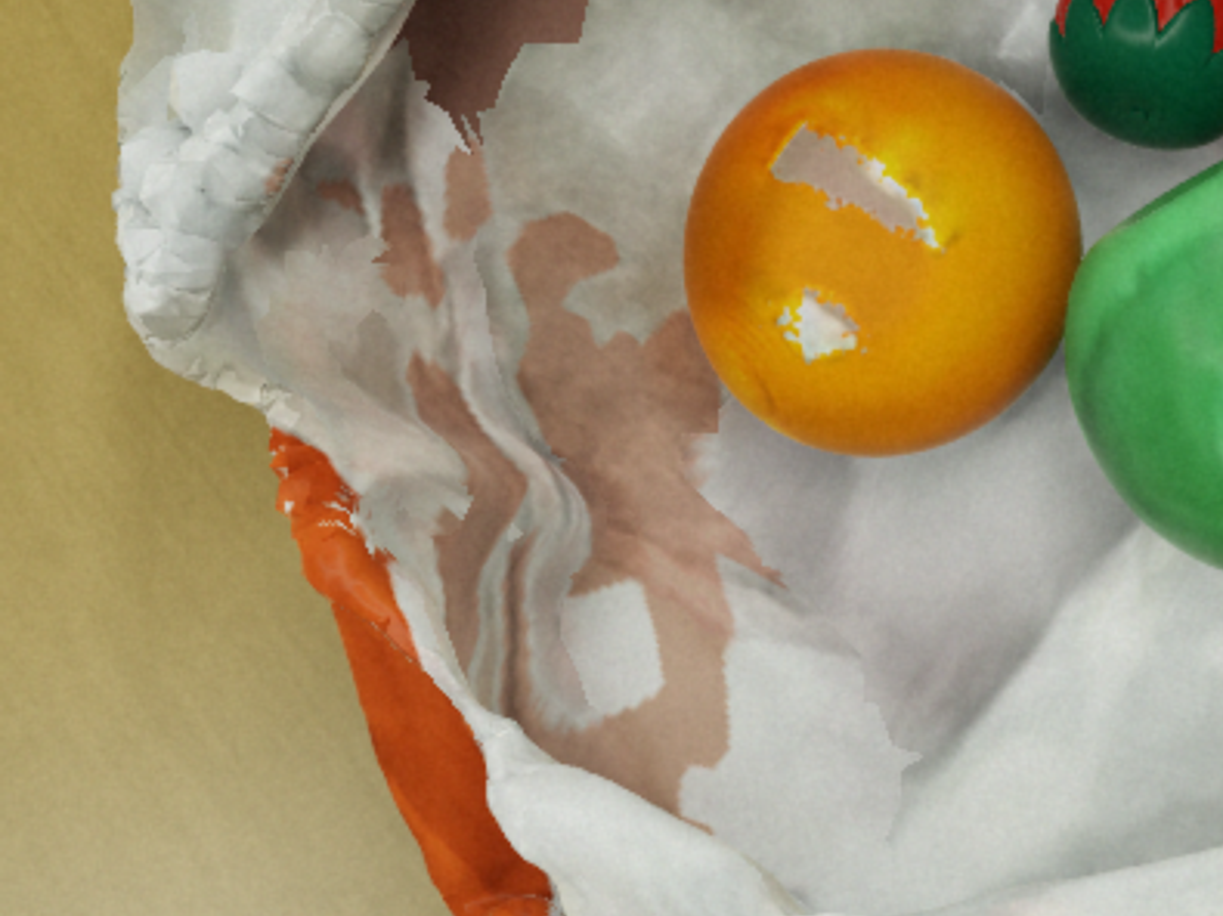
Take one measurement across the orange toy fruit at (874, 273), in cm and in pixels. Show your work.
True size ≈ 7.3 cm
Edge pixels: (832, 452), (928, 52)
Apparent size = √((928 − 832)² + (452 − 52)²) = 411 px
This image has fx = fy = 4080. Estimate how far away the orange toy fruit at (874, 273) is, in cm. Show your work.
Depth = focal length × true size ÷ apparent size = 4080 × 7.3 ÷ 411 = 72.5 cm
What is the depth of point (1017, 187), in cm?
71.5
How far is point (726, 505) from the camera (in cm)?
76.9
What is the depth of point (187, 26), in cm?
69.2
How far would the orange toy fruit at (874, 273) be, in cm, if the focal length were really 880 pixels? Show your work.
Depth = focal length × true size ÷ apparent size = 880 × 7.3 ÷ 411 = 15.6 cm
